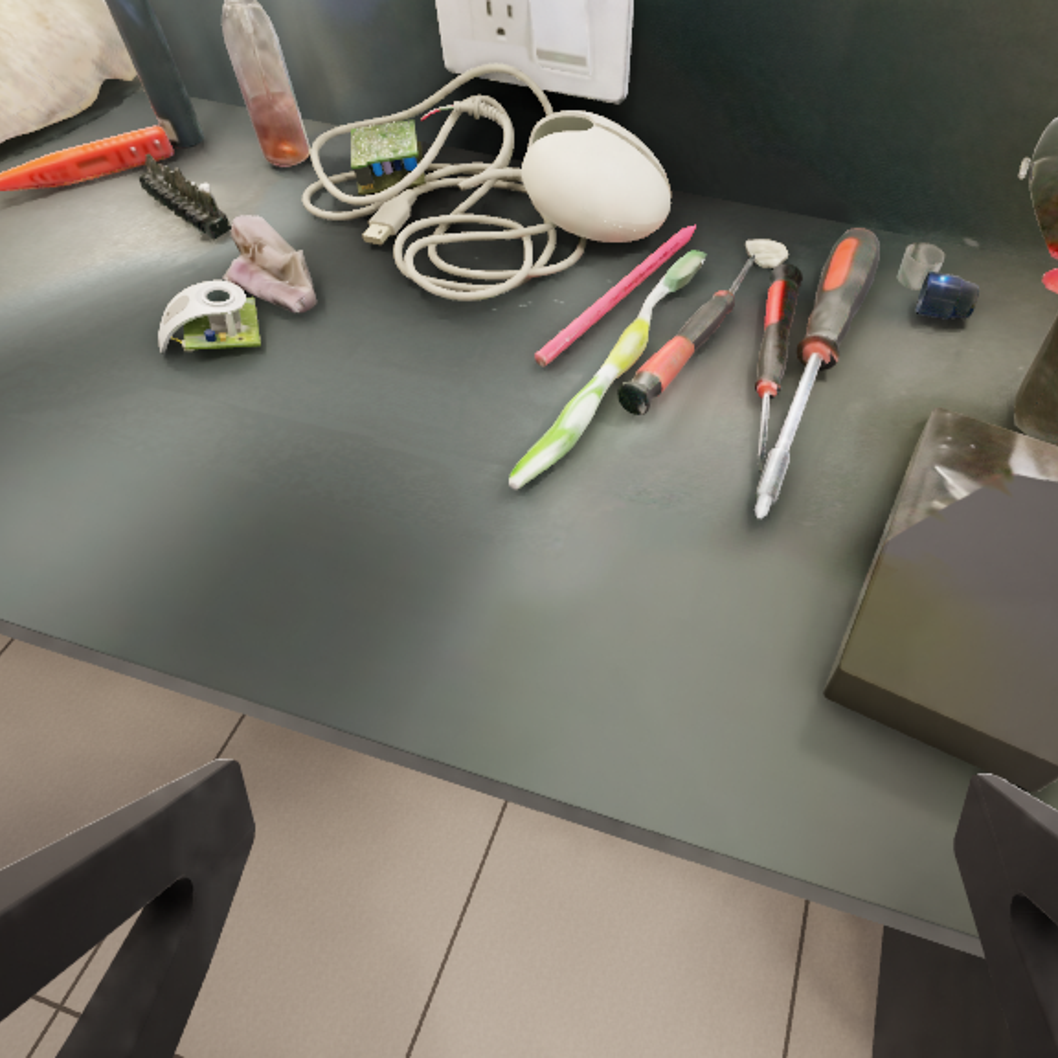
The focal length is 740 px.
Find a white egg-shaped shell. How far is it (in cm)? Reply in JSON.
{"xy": [588, 179], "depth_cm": 40.6}
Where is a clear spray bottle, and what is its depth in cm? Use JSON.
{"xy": [252, 67], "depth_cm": 45.4}
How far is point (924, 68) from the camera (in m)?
0.394
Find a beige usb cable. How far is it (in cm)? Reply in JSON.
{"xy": [384, 206], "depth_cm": 46.3}
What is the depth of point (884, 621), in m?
0.276
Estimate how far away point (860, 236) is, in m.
0.416
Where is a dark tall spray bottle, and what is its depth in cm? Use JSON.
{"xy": [147, 39], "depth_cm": 46.7}
